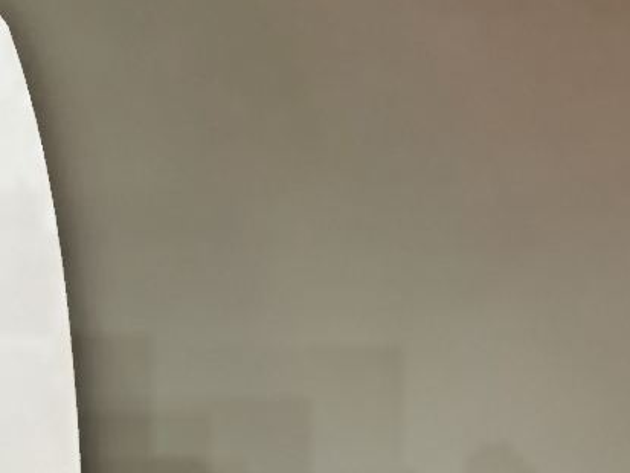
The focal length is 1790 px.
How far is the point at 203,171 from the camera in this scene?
8.16 inches

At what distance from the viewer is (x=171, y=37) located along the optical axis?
0.211m

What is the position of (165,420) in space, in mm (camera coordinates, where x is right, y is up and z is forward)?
(-17, -20, 198)

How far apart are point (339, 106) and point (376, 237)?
16 millimetres

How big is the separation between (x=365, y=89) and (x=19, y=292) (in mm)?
48

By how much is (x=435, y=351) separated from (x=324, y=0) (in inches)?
1.74

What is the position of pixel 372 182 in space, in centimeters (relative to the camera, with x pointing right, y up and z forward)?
(0.7, 0.6, 21.0)

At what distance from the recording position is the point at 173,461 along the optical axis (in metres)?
0.197

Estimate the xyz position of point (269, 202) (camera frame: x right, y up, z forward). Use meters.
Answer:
(-0.005, 0.004, 0.207)

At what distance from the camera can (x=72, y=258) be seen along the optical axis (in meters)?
0.202

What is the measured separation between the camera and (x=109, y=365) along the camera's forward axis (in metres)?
0.199

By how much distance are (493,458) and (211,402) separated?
3.2cm

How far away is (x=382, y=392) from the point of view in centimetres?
20.3

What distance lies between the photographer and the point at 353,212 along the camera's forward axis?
0.684ft

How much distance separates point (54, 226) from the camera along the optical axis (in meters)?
0.199

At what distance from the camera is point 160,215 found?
0.672 ft
